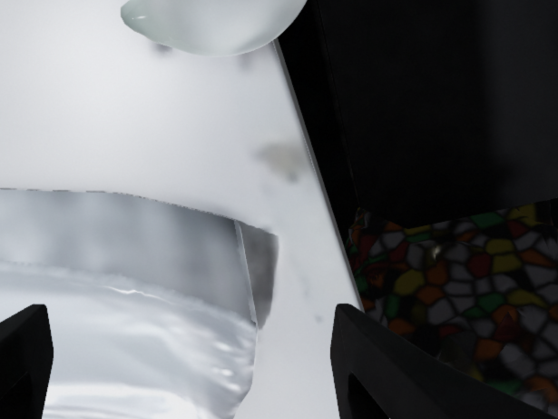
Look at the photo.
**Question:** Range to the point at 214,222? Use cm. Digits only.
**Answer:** 19.2

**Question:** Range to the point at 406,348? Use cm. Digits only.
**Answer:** 9.1

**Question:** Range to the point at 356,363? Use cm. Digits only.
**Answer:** 10.3

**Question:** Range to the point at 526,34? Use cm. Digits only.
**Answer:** 68.9

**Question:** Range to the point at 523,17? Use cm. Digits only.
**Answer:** 67.6

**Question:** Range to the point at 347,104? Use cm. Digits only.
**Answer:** 73.0

